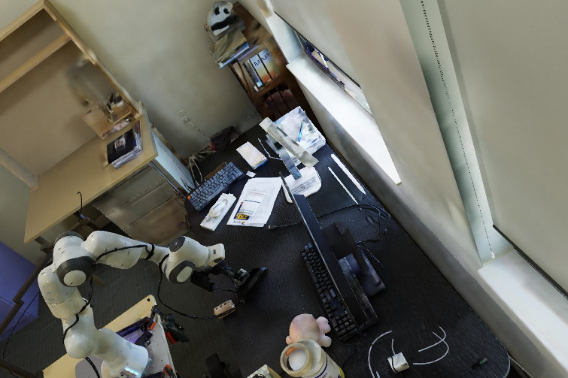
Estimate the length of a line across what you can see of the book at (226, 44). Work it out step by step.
Physical size ≈ 21.2 cm
Endpoints: (213, 54), (242, 33)
Size in pixels = √((242 - 213)² + (54 - 33)²) = 36 px
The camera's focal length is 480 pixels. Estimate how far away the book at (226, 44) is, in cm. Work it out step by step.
Depth = focal length × physical size / size in pixels = 480 × 21.2 / 36 = 282.7 cm
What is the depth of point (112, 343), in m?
1.829
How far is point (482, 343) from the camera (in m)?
1.434
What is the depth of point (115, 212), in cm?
330.4
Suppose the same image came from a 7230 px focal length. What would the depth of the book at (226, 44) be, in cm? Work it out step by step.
Depth = focal length × physical size / size in pixels = 7230 × 21.2 / 36 = 4257.7 cm
